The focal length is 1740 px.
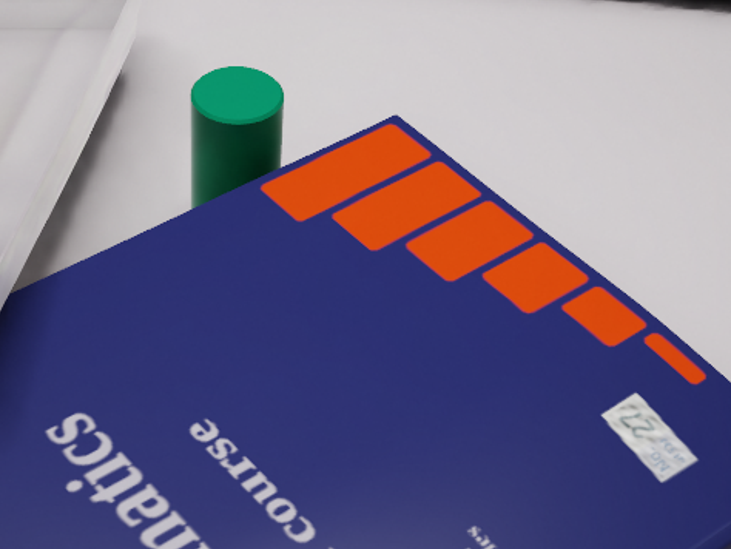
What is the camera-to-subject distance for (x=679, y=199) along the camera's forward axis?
2.007 feet

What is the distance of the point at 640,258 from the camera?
23.16 inches

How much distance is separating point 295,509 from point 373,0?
0.30 meters

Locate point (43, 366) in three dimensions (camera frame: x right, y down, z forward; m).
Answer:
(-0.087, 0.025, 0.470)

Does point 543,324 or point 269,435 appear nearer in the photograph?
point 269,435

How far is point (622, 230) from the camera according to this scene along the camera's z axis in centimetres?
59.8

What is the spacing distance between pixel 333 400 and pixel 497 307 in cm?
6.0

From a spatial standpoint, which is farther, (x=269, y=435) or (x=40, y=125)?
(x=40, y=125)

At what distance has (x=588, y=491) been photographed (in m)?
0.45

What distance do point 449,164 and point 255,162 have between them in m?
0.06

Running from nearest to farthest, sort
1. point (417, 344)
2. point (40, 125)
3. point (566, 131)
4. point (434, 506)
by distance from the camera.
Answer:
point (434, 506) < point (417, 344) < point (40, 125) < point (566, 131)

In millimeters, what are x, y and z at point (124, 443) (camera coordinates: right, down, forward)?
(-63, 44, 452)

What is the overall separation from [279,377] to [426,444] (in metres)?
0.04

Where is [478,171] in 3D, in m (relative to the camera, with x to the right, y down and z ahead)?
(0.040, -0.036, 0.616)

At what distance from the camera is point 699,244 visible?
1.953 feet

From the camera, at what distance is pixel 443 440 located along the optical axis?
460 millimetres

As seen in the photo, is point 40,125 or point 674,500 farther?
point 40,125

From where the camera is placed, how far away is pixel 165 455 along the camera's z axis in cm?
45.0

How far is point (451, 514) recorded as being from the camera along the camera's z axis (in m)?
0.44

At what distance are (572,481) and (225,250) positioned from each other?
0.12m

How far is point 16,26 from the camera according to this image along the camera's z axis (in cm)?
64.1

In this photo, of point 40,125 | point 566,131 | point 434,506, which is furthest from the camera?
point 566,131

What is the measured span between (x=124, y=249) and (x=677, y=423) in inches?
6.50
